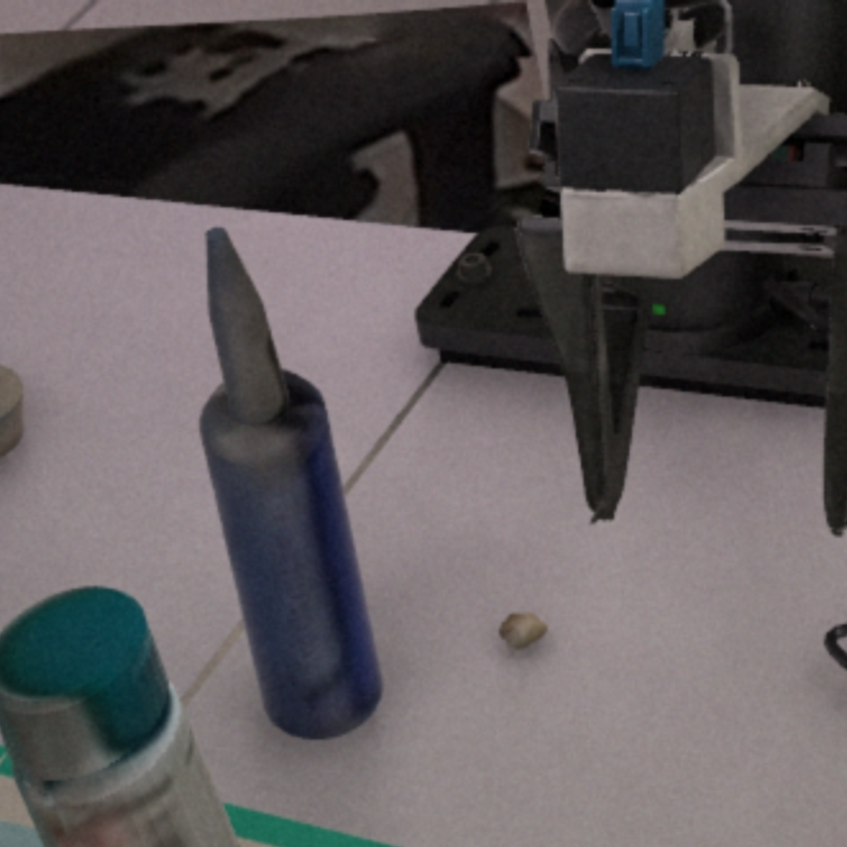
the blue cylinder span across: 1.5 inches
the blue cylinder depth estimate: 39.2 inches
